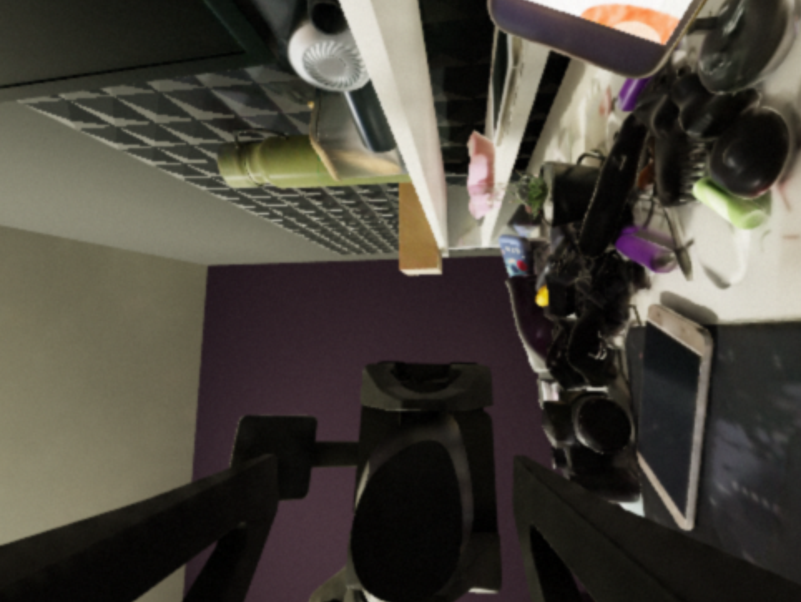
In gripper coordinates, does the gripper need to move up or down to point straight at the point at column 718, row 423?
It's down.
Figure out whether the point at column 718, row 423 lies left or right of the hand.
It's right for the point at column 718, row 423.
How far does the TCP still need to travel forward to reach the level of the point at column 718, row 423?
0.131 meters or so.
